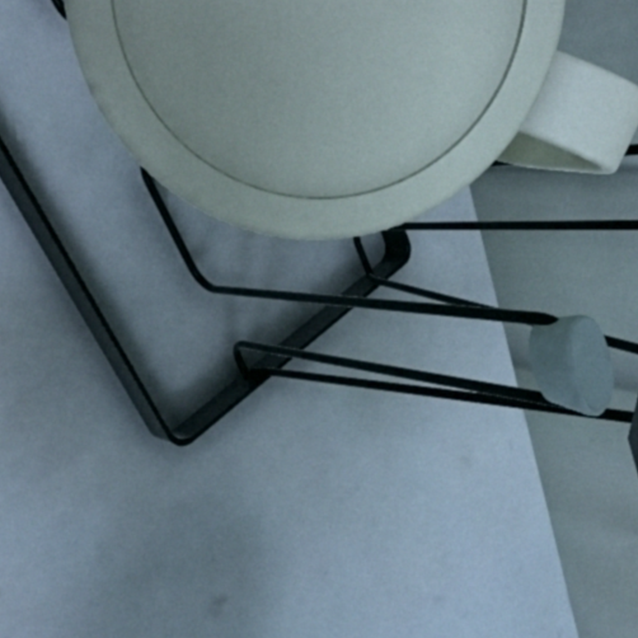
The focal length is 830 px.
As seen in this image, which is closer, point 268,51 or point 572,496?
point 268,51

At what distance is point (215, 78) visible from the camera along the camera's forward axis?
0.444 ft

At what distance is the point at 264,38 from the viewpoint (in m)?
0.135

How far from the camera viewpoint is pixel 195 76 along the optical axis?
0.442ft

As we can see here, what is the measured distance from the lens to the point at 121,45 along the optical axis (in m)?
0.132

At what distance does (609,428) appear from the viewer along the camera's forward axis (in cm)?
39.6

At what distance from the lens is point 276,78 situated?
13.7 centimetres

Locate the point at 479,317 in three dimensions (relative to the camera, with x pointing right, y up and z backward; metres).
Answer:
(0.037, 0.000, -0.192)

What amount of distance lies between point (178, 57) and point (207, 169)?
1.8 cm

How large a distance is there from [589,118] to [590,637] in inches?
16.43

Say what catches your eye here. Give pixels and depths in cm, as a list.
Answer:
- black wire cup rack (559, 375): 17.7 cm

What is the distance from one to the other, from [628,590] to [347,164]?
381 millimetres

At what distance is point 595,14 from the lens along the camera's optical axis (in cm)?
30.8

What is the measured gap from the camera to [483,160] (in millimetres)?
143

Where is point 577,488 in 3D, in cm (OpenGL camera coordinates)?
(13.5, -8.9, -43.1)

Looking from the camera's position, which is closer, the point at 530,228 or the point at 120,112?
the point at 120,112

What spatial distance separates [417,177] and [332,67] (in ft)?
0.075

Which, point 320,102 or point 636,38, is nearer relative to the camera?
point 320,102
